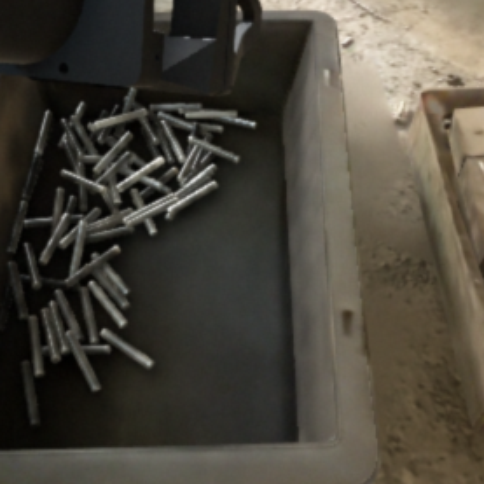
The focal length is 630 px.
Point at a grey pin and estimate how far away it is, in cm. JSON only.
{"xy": [35, 362], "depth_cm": 50.1}
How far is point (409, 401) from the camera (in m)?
0.50
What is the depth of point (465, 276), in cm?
48.7
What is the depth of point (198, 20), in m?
0.22
